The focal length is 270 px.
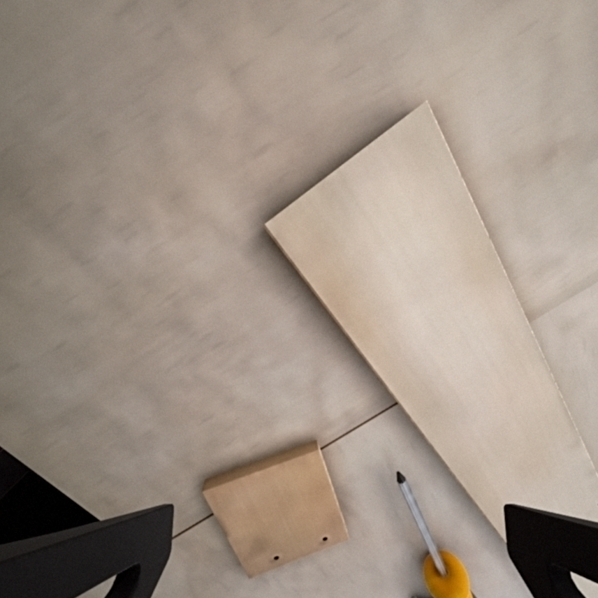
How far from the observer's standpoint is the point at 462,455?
15.3cm

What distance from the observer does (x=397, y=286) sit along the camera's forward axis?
0.123 m

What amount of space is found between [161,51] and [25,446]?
0.617ft

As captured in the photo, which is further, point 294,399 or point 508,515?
point 294,399

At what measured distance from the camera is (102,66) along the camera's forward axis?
10.7 cm

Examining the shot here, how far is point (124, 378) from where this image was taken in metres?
0.136

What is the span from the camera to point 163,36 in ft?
0.347

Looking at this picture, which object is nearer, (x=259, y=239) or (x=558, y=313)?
(x=259, y=239)

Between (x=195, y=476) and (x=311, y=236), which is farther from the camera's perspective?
(x=195, y=476)

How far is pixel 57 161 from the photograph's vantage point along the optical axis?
113 millimetres

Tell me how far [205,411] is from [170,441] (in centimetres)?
2.6

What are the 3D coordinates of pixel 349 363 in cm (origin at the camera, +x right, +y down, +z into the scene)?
(3.0, 3.7, 14.6)

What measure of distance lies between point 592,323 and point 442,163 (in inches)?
6.07

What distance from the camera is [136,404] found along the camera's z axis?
140 millimetres

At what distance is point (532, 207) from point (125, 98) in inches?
7.68

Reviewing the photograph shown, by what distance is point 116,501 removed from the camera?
0.501ft

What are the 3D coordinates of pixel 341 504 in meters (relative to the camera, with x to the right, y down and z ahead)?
(0.030, 0.136, 0.171)
